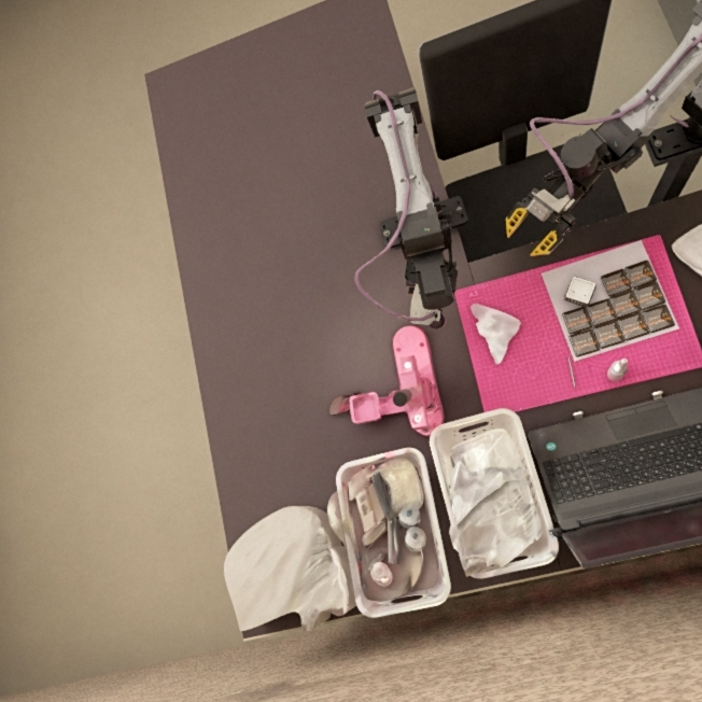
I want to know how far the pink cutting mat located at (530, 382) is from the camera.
4.5 ft.
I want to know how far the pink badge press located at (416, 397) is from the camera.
4.0 ft.
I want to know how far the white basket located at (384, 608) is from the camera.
4.0 ft.
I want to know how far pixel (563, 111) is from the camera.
5.5 ft.
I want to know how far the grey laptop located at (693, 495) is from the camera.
3.7 ft.
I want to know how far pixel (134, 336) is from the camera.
8.2 ft.
